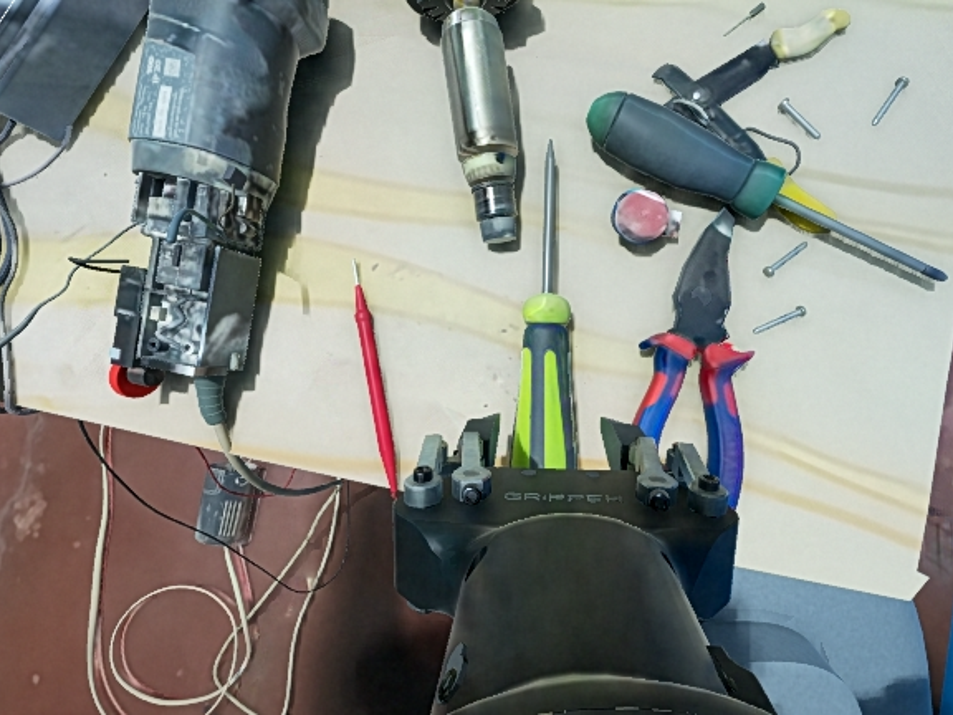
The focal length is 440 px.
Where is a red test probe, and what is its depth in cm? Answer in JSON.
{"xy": [371, 359], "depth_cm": 25.4}
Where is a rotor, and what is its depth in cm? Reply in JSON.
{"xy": [467, 86], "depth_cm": 23.0}
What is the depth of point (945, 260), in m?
0.26
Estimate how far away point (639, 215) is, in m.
0.24
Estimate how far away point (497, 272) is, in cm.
26.3
